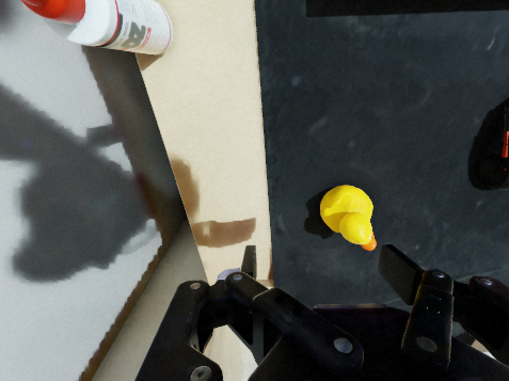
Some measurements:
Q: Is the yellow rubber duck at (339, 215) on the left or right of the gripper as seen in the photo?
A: right
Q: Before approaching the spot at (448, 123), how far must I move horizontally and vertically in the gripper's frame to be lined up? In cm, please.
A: right by 16.8 centimetres, up by 9.6 centimetres
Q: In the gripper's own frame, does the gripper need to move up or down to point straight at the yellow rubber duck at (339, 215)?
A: down
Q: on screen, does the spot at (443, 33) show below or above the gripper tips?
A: above
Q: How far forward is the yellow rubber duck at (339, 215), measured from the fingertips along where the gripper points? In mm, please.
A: 111 millimetres
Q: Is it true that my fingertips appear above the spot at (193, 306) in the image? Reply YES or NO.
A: YES
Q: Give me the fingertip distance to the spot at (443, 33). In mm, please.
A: 234 millimetres
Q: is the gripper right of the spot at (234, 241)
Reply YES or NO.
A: YES
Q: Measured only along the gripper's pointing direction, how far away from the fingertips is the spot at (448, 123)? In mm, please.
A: 112 millimetres
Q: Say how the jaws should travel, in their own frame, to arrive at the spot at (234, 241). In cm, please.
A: left by 8.6 centimetres, down by 6.7 centimetres, forward by 16.1 centimetres
